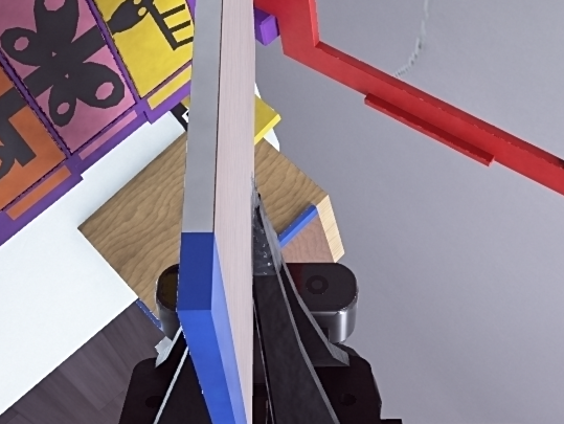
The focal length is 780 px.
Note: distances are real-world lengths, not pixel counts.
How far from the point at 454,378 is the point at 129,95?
5.014 feet

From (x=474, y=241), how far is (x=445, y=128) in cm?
95.3

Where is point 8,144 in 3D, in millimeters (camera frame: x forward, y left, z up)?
(291, 102, 25)

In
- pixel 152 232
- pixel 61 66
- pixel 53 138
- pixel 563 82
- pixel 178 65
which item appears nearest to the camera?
pixel 61 66

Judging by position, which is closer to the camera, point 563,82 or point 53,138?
point 53,138

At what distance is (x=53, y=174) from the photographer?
12.65 inches

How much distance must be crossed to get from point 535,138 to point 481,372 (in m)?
0.756

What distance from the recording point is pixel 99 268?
636 millimetres

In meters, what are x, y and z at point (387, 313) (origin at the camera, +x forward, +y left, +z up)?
(1.793, -0.241, -0.231)

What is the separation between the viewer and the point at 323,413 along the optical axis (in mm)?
210

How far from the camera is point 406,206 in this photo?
1.352 metres

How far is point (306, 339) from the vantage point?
240 mm

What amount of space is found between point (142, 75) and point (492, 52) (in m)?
0.671

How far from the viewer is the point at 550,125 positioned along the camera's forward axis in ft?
2.982

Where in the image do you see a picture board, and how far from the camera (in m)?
(217,66), 0.106 m

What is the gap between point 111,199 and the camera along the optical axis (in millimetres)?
577

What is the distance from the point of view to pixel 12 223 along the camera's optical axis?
32.3 cm

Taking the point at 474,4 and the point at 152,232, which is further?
the point at 474,4
